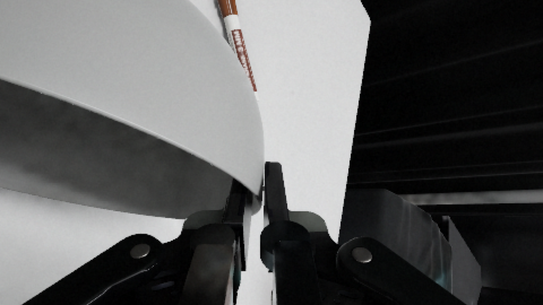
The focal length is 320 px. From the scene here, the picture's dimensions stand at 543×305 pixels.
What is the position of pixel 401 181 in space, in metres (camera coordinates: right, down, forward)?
(0.719, 0.160, 1.761)

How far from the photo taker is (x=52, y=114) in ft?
0.622

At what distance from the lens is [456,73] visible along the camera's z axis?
1.032 meters

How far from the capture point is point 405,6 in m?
0.846

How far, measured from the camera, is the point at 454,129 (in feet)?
4.045

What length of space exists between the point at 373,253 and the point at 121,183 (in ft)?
0.580

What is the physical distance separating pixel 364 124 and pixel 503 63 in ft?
1.705

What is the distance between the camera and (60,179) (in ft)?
0.642

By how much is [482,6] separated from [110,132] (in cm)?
97.5

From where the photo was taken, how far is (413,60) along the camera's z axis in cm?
99.4

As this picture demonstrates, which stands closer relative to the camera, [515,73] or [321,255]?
[321,255]

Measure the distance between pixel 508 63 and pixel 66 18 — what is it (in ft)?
3.889

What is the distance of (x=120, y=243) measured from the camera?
0.083 m

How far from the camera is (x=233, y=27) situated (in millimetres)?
336

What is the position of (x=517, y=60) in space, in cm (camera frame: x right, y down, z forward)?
(72.3, -27.1, 93.4)

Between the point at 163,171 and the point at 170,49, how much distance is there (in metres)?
0.142

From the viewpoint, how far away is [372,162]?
5.323 ft

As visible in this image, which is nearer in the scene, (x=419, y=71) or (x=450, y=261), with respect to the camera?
(x=450, y=261)

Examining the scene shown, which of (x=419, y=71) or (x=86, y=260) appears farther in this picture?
(x=419, y=71)

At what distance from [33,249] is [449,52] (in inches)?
41.79

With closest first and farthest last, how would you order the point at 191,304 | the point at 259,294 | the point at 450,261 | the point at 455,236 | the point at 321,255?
the point at 191,304
the point at 321,255
the point at 259,294
the point at 450,261
the point at 455,236

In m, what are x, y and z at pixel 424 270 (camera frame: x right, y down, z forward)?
(0.307, 0.237, 0.634)

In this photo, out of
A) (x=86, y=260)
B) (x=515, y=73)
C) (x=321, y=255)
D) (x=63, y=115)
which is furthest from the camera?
(x=515, y=73)
